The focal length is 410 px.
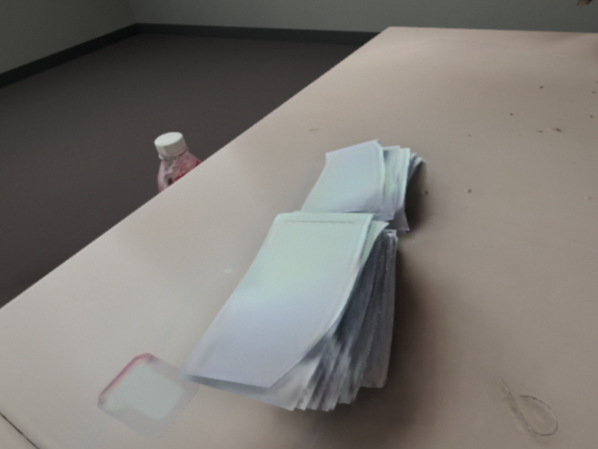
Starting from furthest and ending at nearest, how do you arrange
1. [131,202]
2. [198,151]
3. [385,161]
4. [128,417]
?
[198,151] → [131,202] → [385,161] → [128,417]

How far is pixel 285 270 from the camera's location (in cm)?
15.8

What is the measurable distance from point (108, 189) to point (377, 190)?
1.79 meters

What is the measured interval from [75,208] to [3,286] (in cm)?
41.3

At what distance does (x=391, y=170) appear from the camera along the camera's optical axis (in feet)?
0.79

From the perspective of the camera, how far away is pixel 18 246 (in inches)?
61.74

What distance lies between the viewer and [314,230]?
173 mm

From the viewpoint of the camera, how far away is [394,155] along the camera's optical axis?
255 mm

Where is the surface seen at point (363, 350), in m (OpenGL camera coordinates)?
(0.022, -0.043, -0.140)

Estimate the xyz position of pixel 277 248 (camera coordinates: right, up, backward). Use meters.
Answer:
(-0.008, -0.010, -0.169)

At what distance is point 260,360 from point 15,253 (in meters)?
1.73

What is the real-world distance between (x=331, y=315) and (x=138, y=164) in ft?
6.44

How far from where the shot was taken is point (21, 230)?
5.418 ft

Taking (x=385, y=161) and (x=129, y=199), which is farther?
(x=129, y=199)

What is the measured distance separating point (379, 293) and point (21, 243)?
1772 millimetres

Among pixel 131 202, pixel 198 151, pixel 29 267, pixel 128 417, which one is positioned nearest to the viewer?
pixel 128 417

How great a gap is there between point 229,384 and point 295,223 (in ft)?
0.24

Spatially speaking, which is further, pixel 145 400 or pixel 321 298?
pixel 145 400

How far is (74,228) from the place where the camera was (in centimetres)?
160.8

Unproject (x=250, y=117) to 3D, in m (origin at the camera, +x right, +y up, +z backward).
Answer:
(-0.247, 0.558, -2.166)

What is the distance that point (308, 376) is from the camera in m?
0.13

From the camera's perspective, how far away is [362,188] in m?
0.23

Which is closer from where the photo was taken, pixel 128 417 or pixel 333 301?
pixel 333 301
